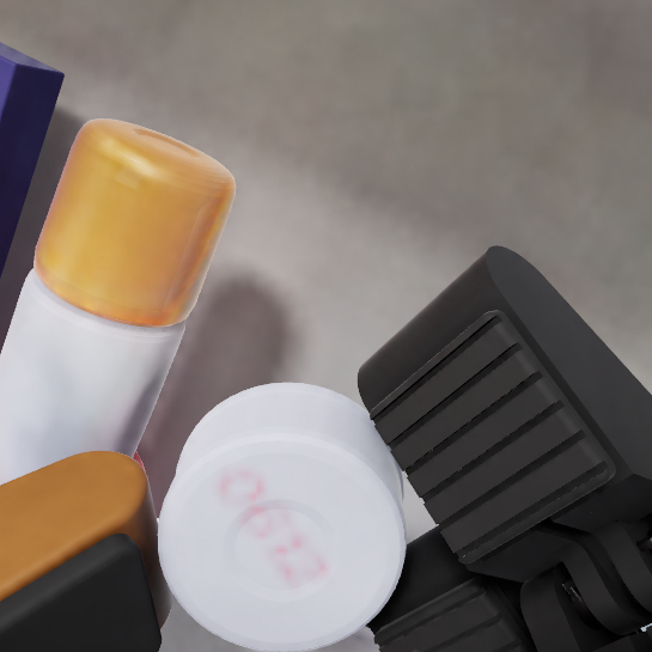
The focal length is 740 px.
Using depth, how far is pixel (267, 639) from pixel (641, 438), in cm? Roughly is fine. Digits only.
5
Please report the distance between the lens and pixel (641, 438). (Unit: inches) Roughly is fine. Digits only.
3
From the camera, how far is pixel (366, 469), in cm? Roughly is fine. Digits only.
9
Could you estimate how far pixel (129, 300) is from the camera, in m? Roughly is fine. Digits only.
0.17
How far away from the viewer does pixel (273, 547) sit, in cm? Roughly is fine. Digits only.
9
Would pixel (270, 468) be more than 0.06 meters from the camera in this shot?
Yes.
